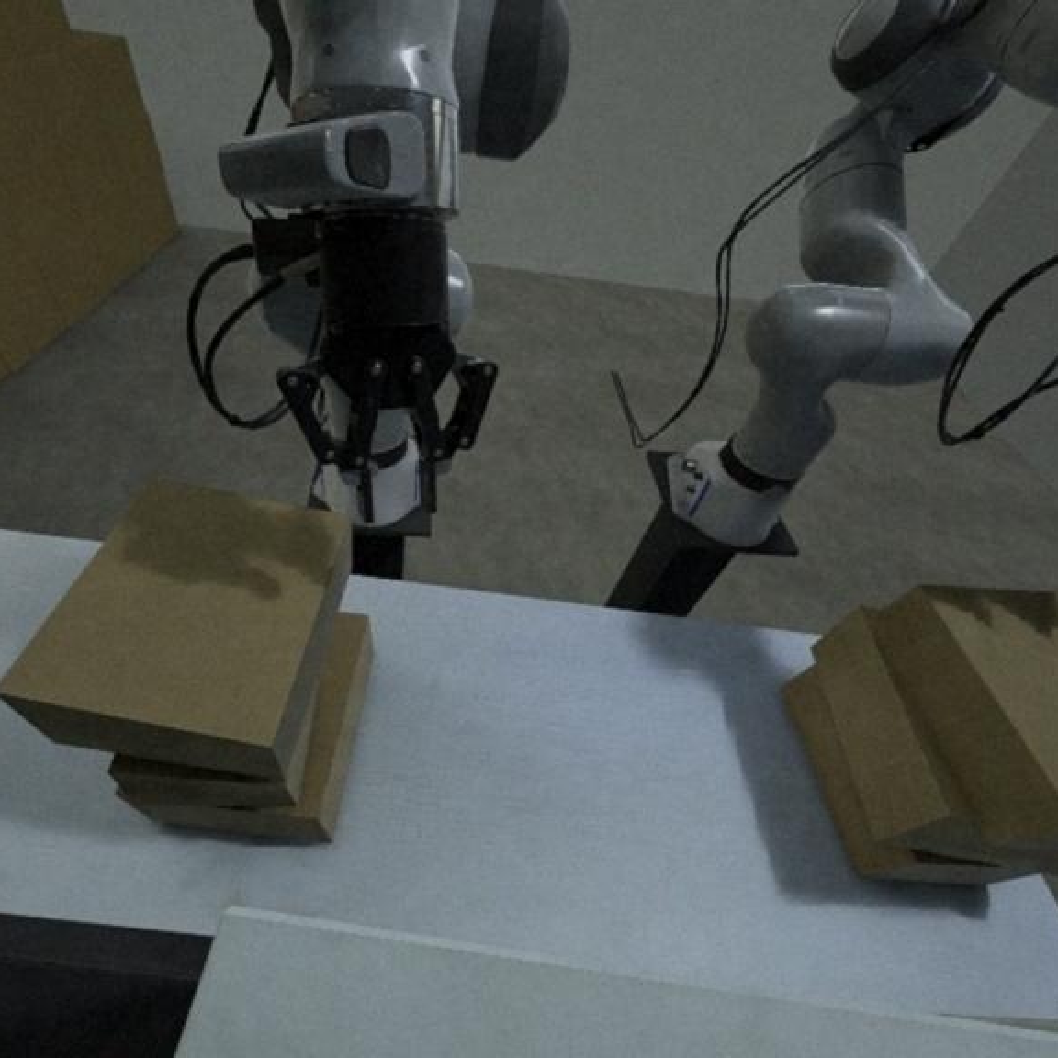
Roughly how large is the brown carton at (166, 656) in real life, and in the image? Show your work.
Actual size: about 23.5 cm
Edges: (147, 758), (199, 487)
Size in the image = sqrt((199 - 147)^2 + (758 - 487)^2) = 276 px
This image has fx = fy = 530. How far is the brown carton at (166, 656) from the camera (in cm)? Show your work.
Distance from the camera = focal length * actual size / size in the image = 530 * 23.5 / 276 = 45.1 cm
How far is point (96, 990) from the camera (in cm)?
47.2
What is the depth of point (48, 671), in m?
0.374
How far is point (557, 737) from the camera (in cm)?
65.5
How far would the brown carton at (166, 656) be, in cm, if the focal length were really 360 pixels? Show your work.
Distance from the camera = focal length * actual size / size in the image = 360 * 23.5 / 276 = 30.7 cm
